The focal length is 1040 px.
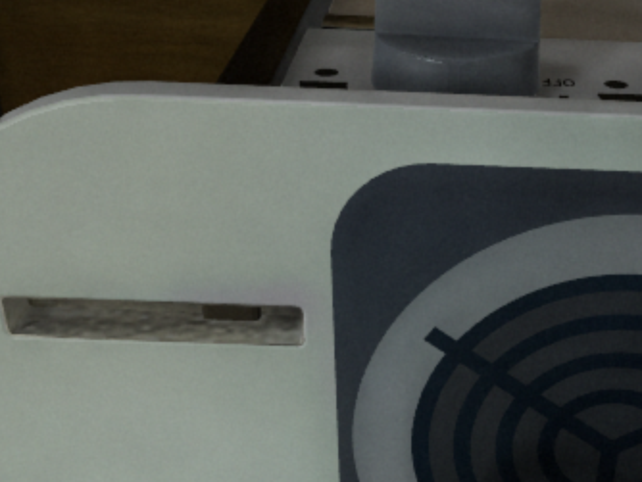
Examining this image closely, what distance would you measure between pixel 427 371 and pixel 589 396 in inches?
1.42

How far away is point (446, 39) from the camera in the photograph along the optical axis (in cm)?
24.2

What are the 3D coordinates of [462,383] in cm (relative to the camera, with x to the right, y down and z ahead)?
(3.1, 3.1, 22.4)

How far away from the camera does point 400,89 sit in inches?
9.41

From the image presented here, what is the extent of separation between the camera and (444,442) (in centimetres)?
23.2

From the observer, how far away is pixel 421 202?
20.6 cm

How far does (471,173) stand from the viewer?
0.20 m

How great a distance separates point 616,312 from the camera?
21.1 centimetres

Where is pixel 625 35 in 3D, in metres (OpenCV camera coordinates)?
(0.086, -0.058, 0.294)

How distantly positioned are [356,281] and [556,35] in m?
0.12

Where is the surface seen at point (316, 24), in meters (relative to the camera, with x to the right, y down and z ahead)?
(-0.001, -0.063, 0.316)

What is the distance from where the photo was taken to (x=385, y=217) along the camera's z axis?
208 millimetres

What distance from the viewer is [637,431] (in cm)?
22.4

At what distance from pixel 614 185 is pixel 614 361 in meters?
0.04

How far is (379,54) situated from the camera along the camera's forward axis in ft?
0.80
